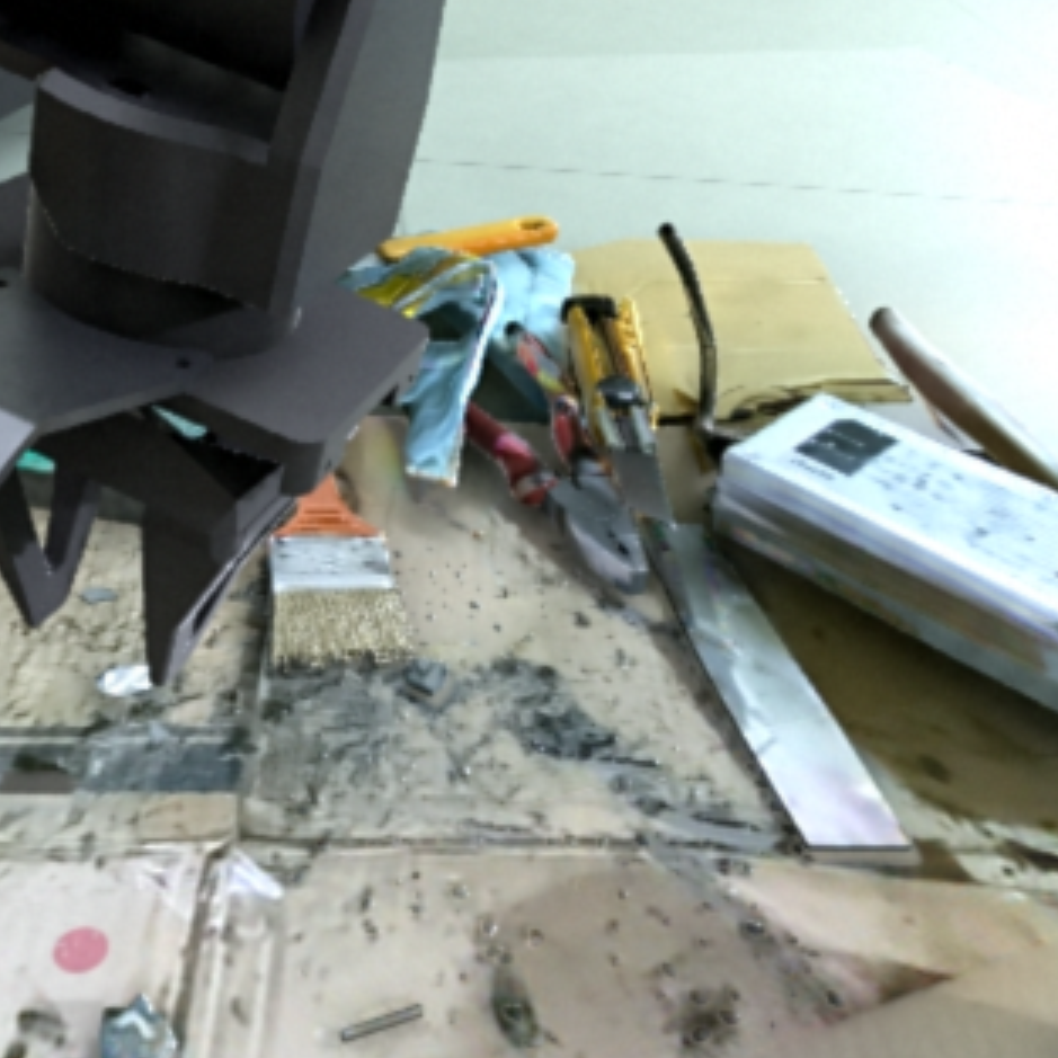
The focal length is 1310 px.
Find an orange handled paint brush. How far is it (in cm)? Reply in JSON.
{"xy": [346, 616], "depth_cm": 41.6}
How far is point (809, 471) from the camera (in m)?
0.461
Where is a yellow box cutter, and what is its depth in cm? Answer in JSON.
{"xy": [620, 407], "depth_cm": 49.3}
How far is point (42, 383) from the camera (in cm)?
23.1
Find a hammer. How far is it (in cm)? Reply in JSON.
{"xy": [1019, 441], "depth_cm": 53.3}
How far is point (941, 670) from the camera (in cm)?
43.8
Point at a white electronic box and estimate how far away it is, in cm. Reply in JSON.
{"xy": [1022, 599], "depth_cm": 40.2}
